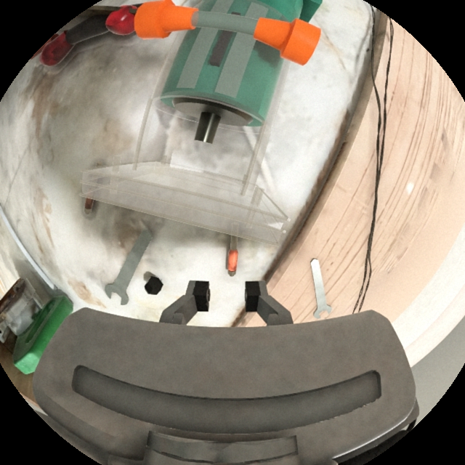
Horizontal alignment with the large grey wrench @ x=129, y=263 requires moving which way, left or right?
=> left
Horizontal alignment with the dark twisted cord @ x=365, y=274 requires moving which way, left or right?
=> right
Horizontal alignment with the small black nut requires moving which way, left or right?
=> left
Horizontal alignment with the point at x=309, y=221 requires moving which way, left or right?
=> right
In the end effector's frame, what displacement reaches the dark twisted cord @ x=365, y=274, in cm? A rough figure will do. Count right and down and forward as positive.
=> 16, 2, 3
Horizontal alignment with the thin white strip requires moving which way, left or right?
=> left
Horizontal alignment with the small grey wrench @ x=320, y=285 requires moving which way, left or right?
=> right
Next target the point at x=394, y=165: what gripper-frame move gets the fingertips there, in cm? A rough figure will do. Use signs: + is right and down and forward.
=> 16, -10, 3
